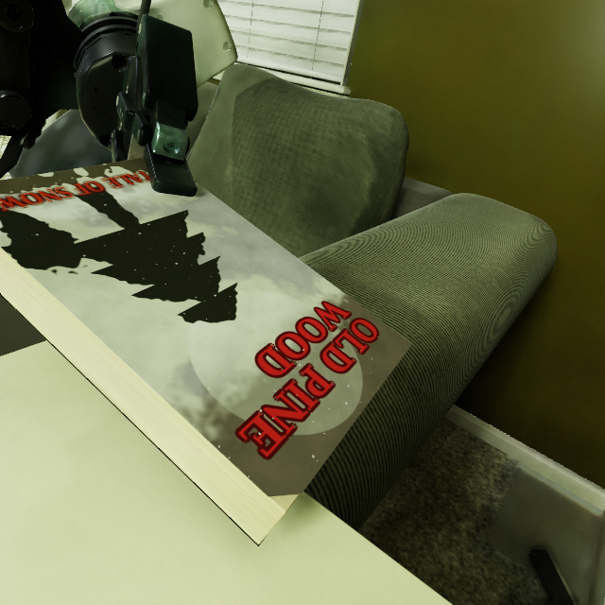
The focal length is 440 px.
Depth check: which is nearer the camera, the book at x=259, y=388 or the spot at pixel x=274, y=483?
spot at pixel x=274, y=483
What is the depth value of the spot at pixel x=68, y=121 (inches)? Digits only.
45.0
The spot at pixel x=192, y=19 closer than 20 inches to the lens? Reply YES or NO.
YES
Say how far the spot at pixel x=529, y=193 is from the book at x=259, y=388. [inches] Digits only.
46.0
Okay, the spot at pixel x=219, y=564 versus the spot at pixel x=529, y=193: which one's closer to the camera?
spot at pixel x=219, y=564
